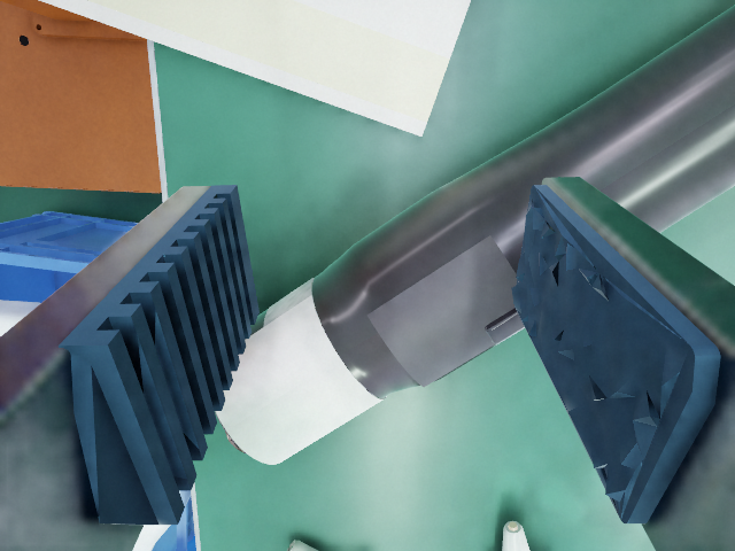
I'd like the distance from the camera to the point at <571, 29>. (in centimetres) No need to be exact. roughly 12 centimeters
Is the point at <146, 229> nearer the camera than the point at <449, 232>, or is it the reverse? the point at <146, 229>
Depth reading at the point at <374, 266>? (in centimetres) No need to be exact. roughly 10 centimeters
What is the distance between the camera and the point at <188, 12>? (in centimetres) No need to be exact. roughly 12 centimeters
